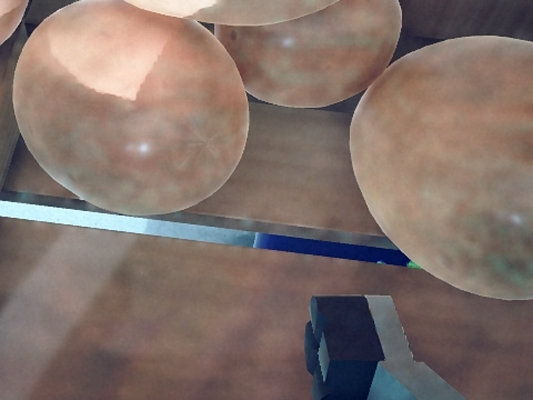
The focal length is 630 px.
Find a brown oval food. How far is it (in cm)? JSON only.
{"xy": [92, 85], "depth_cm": 13.7}
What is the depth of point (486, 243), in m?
0.126
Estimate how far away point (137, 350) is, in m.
0.170
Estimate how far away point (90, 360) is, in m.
0.169
